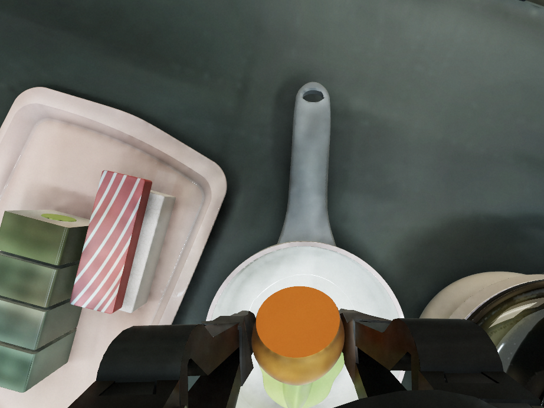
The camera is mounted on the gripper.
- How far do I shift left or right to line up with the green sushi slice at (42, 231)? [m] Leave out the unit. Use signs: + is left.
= 0.138
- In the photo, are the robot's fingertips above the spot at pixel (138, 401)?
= yes
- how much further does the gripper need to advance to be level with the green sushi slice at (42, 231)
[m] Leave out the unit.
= 0.029
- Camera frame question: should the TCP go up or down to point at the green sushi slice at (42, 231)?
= up
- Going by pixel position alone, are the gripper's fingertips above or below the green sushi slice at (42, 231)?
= below
